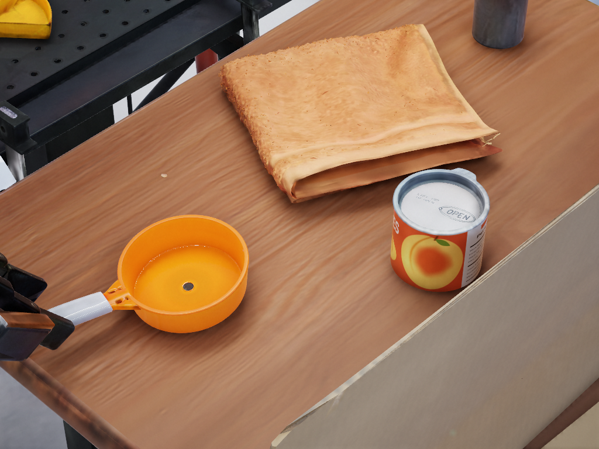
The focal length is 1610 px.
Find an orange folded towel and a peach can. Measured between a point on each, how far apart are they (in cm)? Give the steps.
Orange folded towel: pixel (307, 108), depth ≈ 123.0 cm
Peach can: pixel (467, 200), depth ≈ 110.9 cm
Offset in the image plane ≈ 13.1 cm
Depth offset = 123.0 - 110.9 = 12.1 cm
Distance = √(offset in the image plane² + depth offset²) = √(13.1² + 12.1²) = 17.8 cm
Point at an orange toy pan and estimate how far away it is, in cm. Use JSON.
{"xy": [186, 277], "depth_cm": 111.5}
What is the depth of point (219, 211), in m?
1.175
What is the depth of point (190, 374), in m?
1.059
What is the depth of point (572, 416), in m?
1.196
